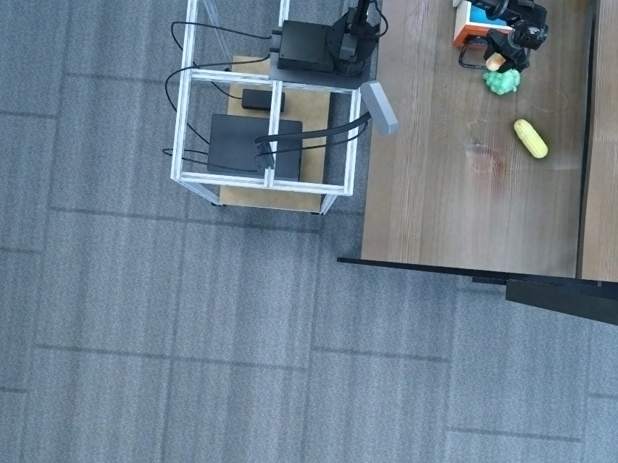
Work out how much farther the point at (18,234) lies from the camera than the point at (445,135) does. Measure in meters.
Approximately 0.69 m

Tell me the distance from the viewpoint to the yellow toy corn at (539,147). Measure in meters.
Approximately 1.11 m

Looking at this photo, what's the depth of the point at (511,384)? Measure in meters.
Approximately 1.84 m

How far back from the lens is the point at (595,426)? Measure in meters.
Approximately 1.84 m

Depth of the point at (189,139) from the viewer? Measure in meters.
Approximately 1.85 m

